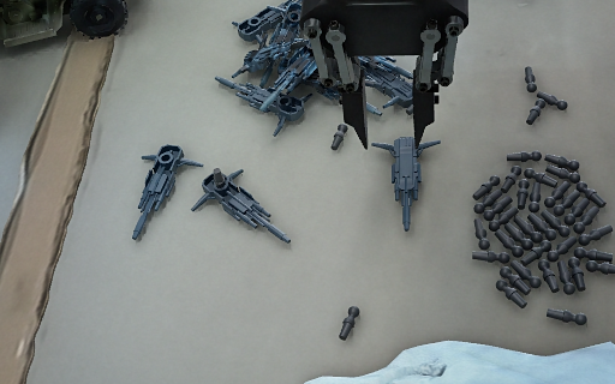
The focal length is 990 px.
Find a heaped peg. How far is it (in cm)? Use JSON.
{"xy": [485, 257], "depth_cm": 61.0}
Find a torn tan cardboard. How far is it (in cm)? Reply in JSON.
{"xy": [25, 228], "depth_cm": 67.2}
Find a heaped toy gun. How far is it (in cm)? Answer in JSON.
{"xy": [300, 65], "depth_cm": 70.3}
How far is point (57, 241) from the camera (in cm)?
66.1
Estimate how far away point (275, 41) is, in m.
0.751
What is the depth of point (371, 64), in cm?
71.1
